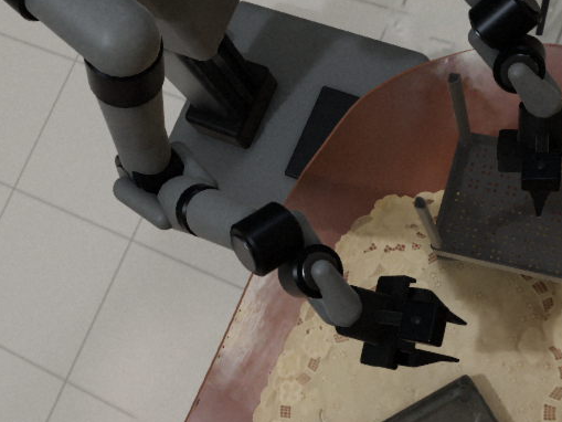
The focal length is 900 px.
[request] So is the dark grey perforated tray at pixel (x=468, y=151) further from the camera than 200 cm, would you say?
a) No b) Yes
[reply] a) No
[request] Guess how far the point at (x=160, y=215) is from the lens.
a) 158.6 cm b) 55.3 cm c) 111.7 cm d) 78.6 cm
[reply] c) 111.7 cm
[request] Which lies at the greater depth: the point at (x=228, y=98) or the leg pole at pixel (x=458, y=107)?
a) the point at (x=228, y=98) b) the leg pole at pixel (x=458, y=107)
[reply] a) the point at (x=228, y=98)
[request] camera to the point at (x=194, y=177) distance pls
a) 114.8 cm b) 64.8 cm c) 203.4 cm d) 360.4 cm
[reply] a) 114.8 cm
[request] Does the point at (x=425, y=356) lie farther from the camera than the point at (x=529, y=206)?
a) No b) Yes
[reply] a) No
[request] I'm wondering how far the dark grey perforated tray at pixel (x=468, y=151) is from the leg pole at pixel (x=458, y=107).
a) 4.3 cm b) 8.2 cm c) 15.5 cm d) 2.3 cm
[reply] c) 15.5 cm
